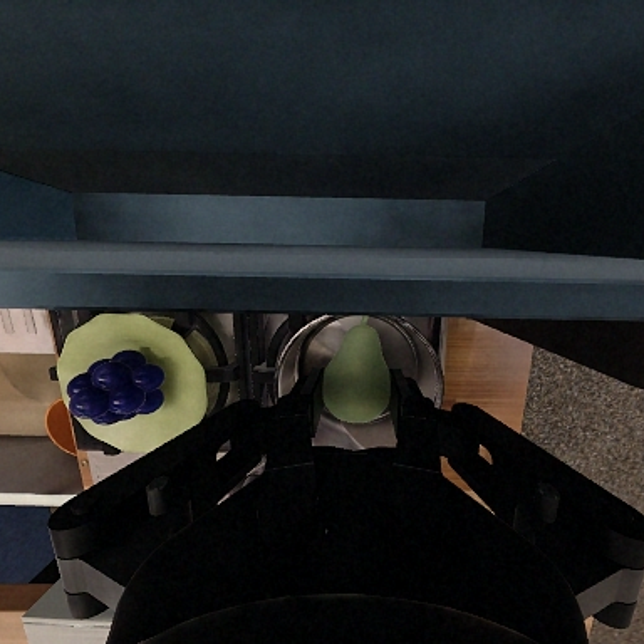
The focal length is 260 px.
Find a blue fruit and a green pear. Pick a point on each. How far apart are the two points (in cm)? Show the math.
Blue fruit: at (88, 391), depth: about 14.1 cm
Green pear: at (344, 396), depth: about 13.3 cm
Offset in the image plane: about 14.1 cm
Depth offset = 14.1 - 13.3 = 0.8 cm
Straight-line distance = sqrt(offset in the image plane^2 + depth offset^2) = sqrt(14.1^2 + 0.8^2) = 14.1 cm
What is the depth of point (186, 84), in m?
0.06
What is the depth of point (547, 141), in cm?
8.1
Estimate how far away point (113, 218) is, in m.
0.14
